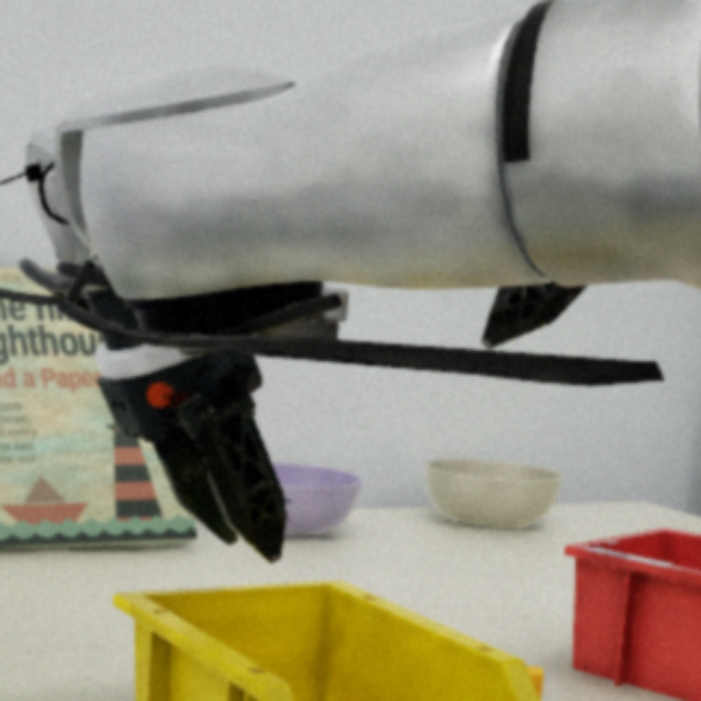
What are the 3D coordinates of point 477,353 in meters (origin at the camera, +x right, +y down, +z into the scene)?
(0.033, 0.001, 0.366)

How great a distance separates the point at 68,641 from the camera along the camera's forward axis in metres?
0.782

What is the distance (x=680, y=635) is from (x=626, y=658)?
0.036m

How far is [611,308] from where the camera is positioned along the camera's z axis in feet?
4.900

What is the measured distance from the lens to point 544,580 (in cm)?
105.8

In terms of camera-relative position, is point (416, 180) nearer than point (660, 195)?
No

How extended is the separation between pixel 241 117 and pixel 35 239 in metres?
0.838

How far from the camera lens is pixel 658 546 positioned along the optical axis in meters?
0.875

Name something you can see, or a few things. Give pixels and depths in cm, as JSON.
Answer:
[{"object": "beige bowl", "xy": [522, 500], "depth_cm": 124.1}, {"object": "yellow bin", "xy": [252, 693], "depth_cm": 48.6}]

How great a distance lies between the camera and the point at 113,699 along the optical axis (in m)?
0.683

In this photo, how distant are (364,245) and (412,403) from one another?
1038 millimetres

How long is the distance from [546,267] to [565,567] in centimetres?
82.4

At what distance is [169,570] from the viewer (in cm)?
99.1

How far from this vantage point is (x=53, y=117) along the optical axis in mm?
1159

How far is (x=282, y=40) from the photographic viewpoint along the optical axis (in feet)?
4.149

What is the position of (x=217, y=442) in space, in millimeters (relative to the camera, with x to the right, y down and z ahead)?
(-57, 39, 581)

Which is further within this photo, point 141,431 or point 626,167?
point 141,431

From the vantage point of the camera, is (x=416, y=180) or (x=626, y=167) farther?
(x=416, y=180)
